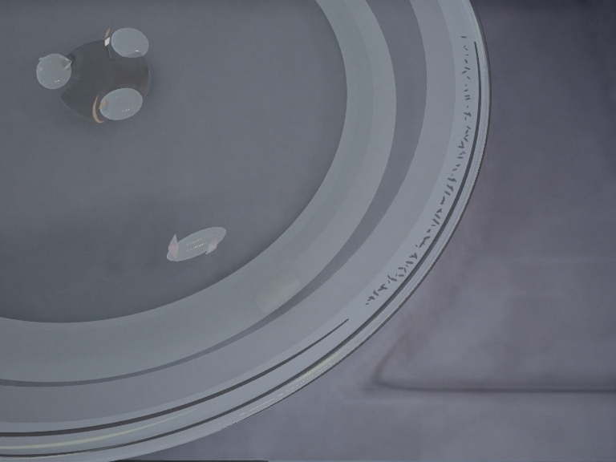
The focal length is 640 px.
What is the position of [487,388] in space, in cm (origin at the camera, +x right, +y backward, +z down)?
(5.5, -19.4, 4.8)

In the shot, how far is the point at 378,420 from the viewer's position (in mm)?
189

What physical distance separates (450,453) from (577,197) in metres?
0.102

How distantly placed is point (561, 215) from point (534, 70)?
64 millimetres

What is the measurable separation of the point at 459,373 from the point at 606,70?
0.139m

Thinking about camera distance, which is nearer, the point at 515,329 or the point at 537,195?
the point at 515,329

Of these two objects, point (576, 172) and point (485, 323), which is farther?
point (576, 172)

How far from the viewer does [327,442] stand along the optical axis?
0.186 meters

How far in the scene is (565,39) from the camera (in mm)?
258

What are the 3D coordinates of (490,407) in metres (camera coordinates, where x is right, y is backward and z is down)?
(0.055, -0.191, 0.053)

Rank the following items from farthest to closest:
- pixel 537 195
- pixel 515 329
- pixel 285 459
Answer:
pixel 537 195 → pixel 515 329 → pixel 285 459

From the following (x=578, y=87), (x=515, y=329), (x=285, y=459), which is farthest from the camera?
(x=578, y=87)

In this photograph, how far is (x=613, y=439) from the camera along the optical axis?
18.7 cm

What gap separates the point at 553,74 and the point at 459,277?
0.320 ft

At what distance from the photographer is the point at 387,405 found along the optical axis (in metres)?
0.191

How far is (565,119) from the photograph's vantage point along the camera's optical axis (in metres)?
0.241

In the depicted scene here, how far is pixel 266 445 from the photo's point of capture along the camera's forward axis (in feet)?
0.607

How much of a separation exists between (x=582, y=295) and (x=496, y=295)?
29 mm

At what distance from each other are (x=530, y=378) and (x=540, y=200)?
2.54 inches

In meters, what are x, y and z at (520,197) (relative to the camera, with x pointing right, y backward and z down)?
(0.075, -0.225, -0.012)

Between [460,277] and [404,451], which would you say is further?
[460,277]

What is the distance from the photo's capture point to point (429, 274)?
0.687 ft

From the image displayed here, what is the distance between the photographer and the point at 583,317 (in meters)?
0.206
